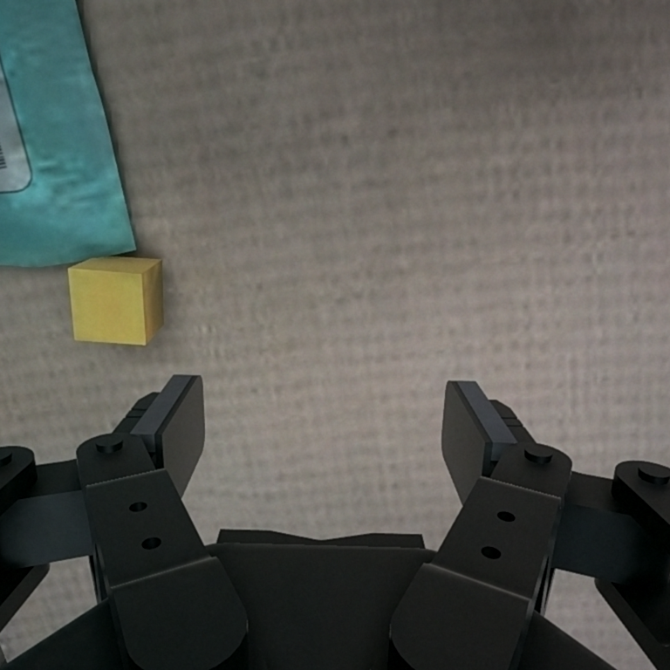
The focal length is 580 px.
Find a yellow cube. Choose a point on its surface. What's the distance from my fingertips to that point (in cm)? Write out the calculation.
Where the fingertips would meet: pixel (323, 412), depth ≈ 15.3 cm
Yellow cube: pixel (133, 285), depth ≈ 26.5 cm
Forward = object depth − fingertip depth = 26.5 − 15.3 = 11.2 cm
Right of the fingertips ≈ -8.5 cm
Down from the fingertips ≈ -4.3 cm
Distance = √(forward² + right² + down²) = √(11.2² + (-8.5)² + (-4.3)²) = 14.7 cm
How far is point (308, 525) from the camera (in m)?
0.345
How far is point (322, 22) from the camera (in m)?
0.263
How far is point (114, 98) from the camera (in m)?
0.274
